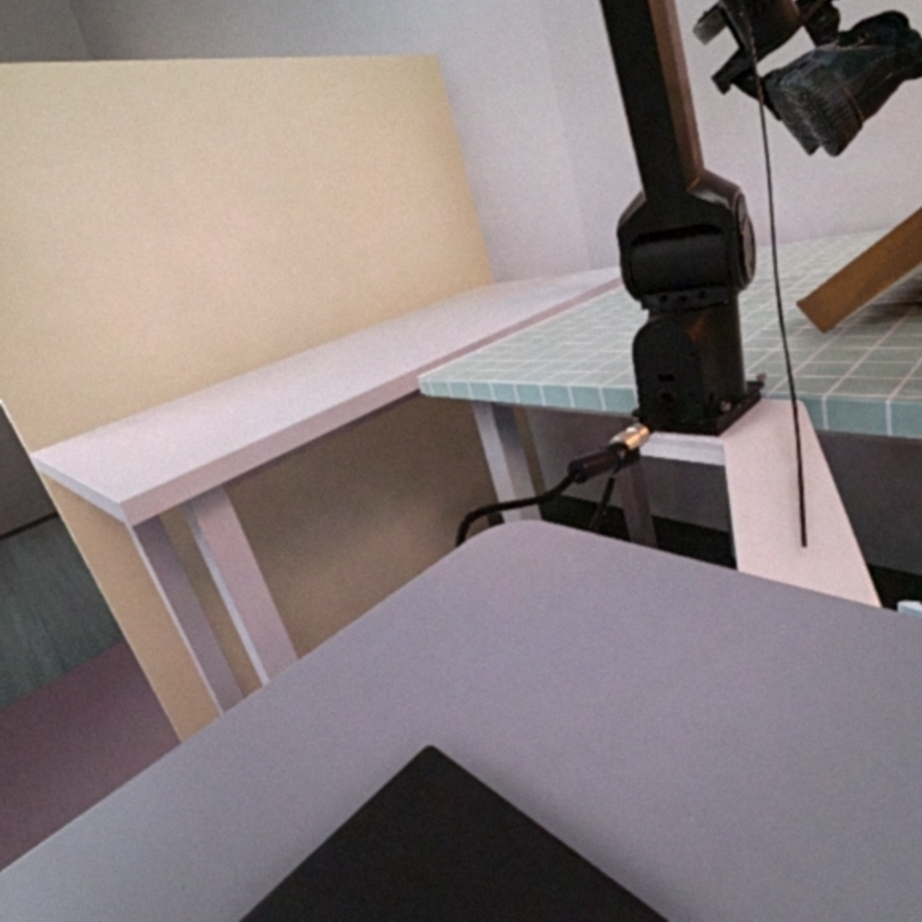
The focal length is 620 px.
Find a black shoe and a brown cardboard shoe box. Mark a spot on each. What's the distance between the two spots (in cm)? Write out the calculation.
Black shoe: at (843, 86), depth ≈ 55.4 cm
Brown cardboard shoe box: at (852, 290), depth ≈ 60.3 cm
Offset in the image plane ≈ 17.6 cm
Depth offset = 60.3 - 55.4 = 4.9 cm
Straight-line distance = √(offset in the image plane² + depth offset²) = √(17.6² + 4.9²) = 18.3 cm
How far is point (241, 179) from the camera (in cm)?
138.5
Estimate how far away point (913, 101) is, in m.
1.042
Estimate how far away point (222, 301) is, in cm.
136.9
